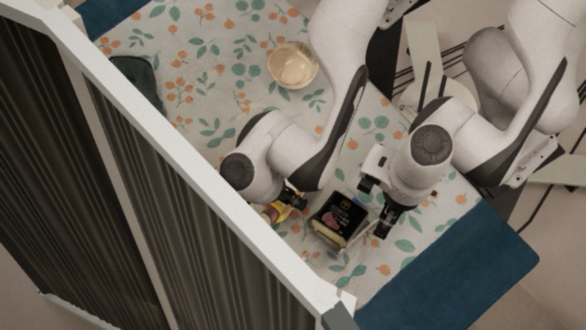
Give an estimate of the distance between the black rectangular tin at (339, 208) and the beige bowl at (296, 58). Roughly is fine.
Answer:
Going straight from the black rectangular tin at (339, 208) to the beige bowl at (296, 58) covers 0.4 meters.
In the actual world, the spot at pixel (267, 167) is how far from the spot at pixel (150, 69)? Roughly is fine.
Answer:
The vector from the spot at pixel (267, 167) to the spot at pixel (150, 69) has a length of 0.6 meters.
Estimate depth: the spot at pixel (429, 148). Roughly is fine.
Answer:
In this image, the depth of the spot at pixel (429, 148) is roughly 1.6 meters.
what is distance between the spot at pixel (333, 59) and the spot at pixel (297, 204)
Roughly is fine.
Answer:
The distance separating the spot at pixel (333, 59) and the spot at pixel (297, 204) is roughly 0.4 meters.
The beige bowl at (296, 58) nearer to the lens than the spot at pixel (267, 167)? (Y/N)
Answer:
N
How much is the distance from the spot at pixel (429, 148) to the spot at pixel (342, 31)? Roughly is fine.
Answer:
The estimated distance from the spot at pixel (342, 31) to the spot at pixel (429, 148) is 0.3 meters.
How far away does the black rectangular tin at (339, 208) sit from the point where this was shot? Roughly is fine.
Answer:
The camera's distance to the black rectangular tin at (339, 208) comes out to 2.0 meters.
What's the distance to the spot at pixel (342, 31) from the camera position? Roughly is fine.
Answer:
From the lens, the spot at pixel (342, 31) is about 1.7 meters away.
